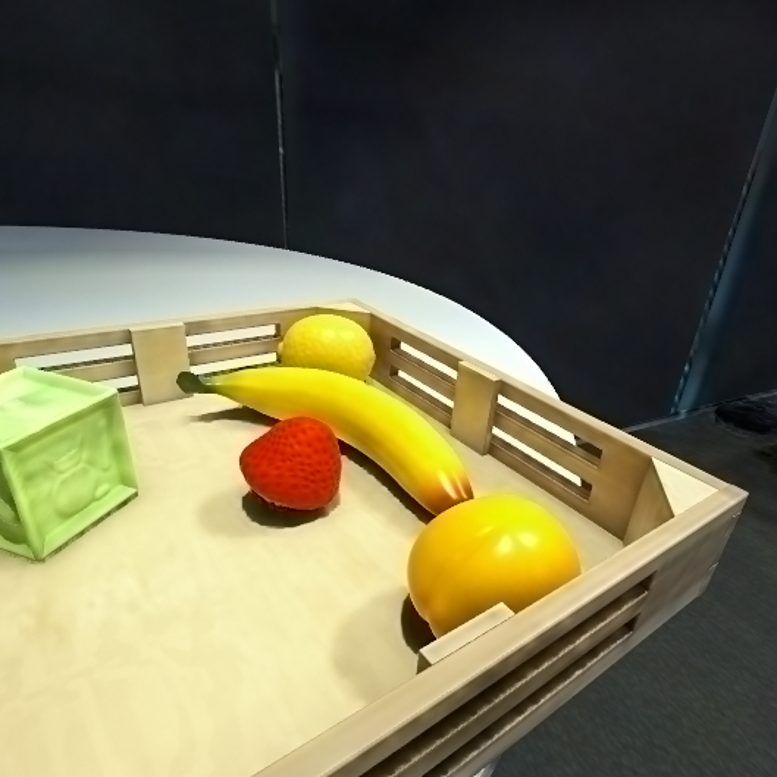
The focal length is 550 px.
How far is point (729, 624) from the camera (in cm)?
124.0
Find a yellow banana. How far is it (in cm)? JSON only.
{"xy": [291, 388], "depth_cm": 31.7}
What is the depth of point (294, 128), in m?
1.038
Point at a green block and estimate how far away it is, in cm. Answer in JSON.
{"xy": [8, 467], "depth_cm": 19.8}
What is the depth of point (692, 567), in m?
0.217
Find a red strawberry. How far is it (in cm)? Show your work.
Pixel: (309, 470)
Edges: (242, 473), (340, 456)
Size in pixels = √((340 − 242)² + (473 − 456)²) = 99 px
Real size ≈ 4.3 cm
Depth = focal length × real size ÷ size in pixels = 550 × 4.3 ÷ 99 = 23.9 cm
